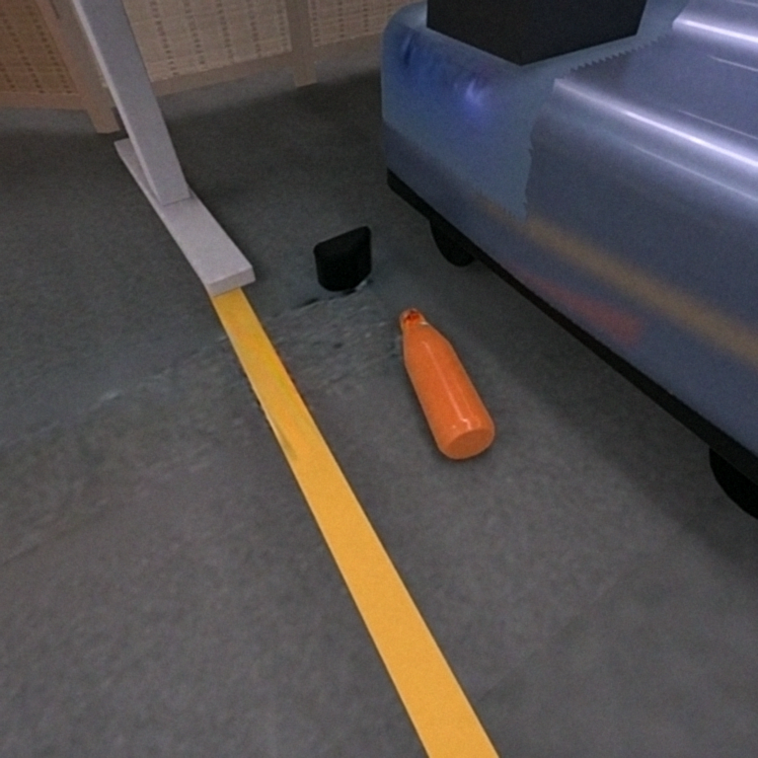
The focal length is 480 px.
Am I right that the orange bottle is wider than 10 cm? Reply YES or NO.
NO
